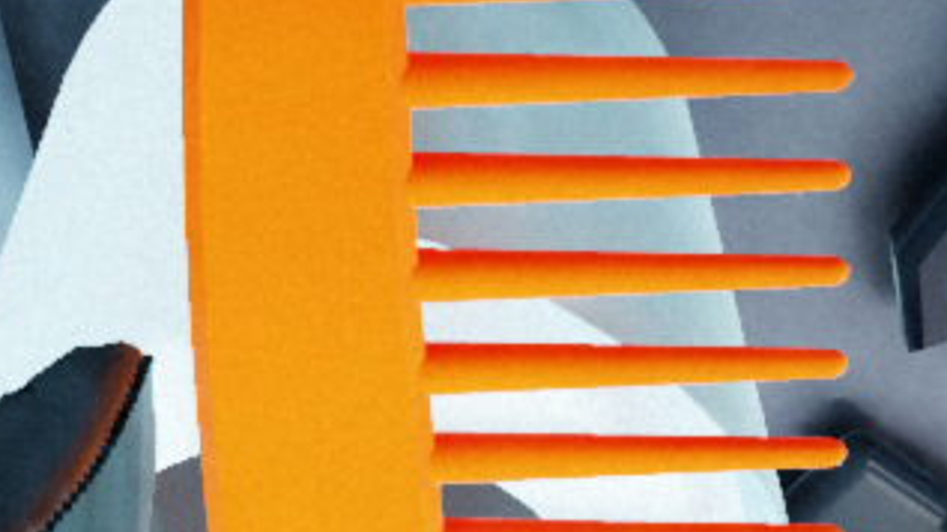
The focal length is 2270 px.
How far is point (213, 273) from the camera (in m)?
0.141
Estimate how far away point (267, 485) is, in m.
0.147
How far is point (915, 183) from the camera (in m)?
0.238
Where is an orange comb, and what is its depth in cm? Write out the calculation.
Position in the image: (303, 115)
Edge pixels: (182, 56), (848, 67)
Size in the image = sqrt((848 - 182)**2 + (67 - 56)**2) = 666 px
Physical size ~ 4.0 cm
Depth = focal length * physical size / size in the image = 2270 * 4.0 / 666 = 13.6 cm
